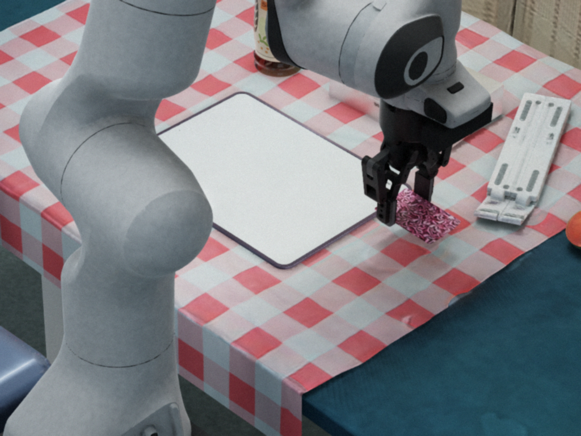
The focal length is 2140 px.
Which would the camera see as farther away: the point at (56, 225) or the point at (42, 378)? -> the point at (56, 225)
Where along the depth axis is the white folded laptop stand at (507, 195), counting from the camera? [m] -> 2.57m
how much deeper in the frame is the point at (523, 40) than the point at (341, 126)
[m] -> 0.42m
What depth does the camera see the point at (506, 284) at? [m] -> 2.45m
Guess how far the point at (520, 280) is from the lens. [m] -> 2.45m
